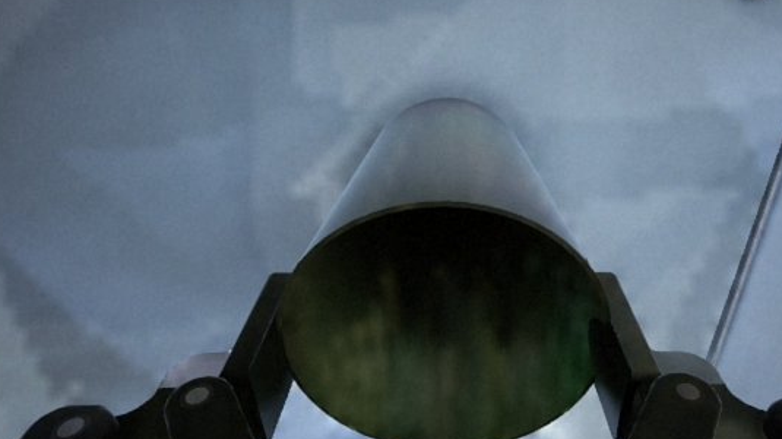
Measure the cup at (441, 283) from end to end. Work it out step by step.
Real span ≈ 7.5 cm
Opposite edges: (330, 212), (594, 380)
Apparent span = √((594 - 330)² + (380 - 212)²) = 313 px
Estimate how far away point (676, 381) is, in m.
0.095
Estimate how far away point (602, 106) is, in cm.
19.5
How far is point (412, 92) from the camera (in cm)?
18.9
